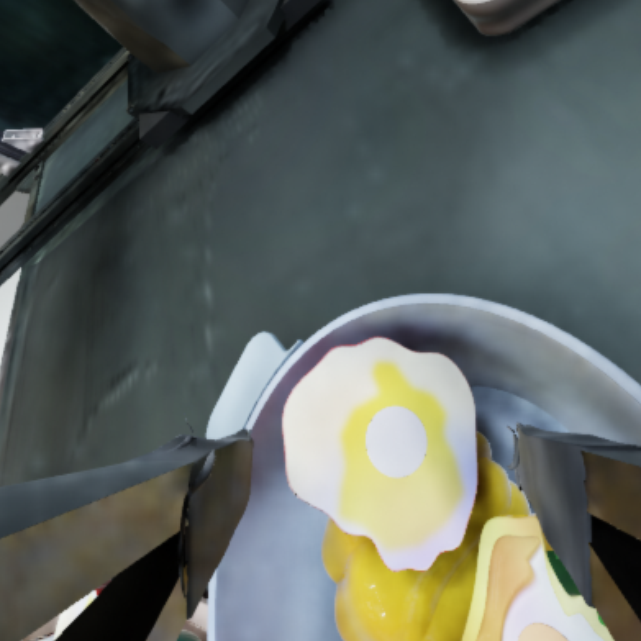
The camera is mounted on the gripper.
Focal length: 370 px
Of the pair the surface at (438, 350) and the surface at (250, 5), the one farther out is the surface at (250, 5).
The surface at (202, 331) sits 23.6 centimetres from the camera.
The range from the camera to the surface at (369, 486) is 10.5 centimetres.
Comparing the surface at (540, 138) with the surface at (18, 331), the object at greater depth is the surface at (18, 331).
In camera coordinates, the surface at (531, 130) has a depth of 13.3 centimetres.
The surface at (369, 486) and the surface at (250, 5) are 31.0 centimetres apart.
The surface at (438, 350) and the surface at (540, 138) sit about 10.0 centimetres from each other.
